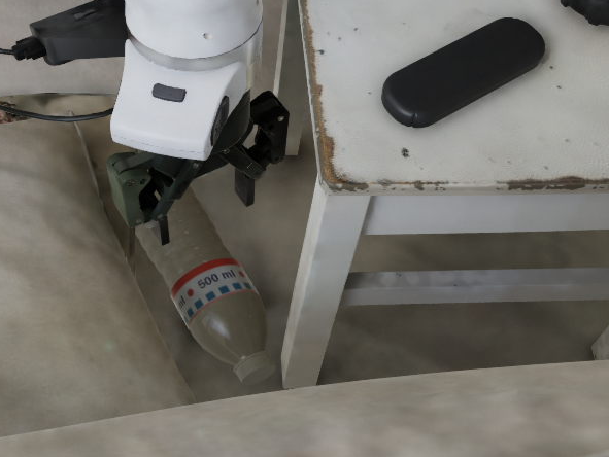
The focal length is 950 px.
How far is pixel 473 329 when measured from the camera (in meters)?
0.816

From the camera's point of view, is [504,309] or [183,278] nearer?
[183,278]

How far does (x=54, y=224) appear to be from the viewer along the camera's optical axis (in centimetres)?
63.2

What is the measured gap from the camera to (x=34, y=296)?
1.903ft

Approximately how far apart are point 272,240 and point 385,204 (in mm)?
298

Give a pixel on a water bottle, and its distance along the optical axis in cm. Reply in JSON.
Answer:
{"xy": [203, 302], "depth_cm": 74.0}

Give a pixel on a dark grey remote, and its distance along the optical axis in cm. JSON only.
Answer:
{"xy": [429, 80], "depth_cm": 55.9}

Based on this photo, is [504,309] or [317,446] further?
[504,309]

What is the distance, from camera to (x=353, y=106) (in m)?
0.558

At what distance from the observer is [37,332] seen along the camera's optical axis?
1.858 feet

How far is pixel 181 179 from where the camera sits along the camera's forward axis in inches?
27.43

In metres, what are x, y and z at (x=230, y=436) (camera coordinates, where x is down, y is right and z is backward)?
(0.083, -0.030, -0.381)

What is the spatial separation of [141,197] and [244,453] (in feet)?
1.268

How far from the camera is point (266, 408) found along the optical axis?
0.409m

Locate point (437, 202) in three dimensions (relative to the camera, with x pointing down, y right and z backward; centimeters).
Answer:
(-1.6, 7.7, -56.3)

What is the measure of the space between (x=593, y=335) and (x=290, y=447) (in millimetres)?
529

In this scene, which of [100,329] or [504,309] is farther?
[504,309]

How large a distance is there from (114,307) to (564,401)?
323 mm

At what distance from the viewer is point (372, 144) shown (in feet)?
1.785
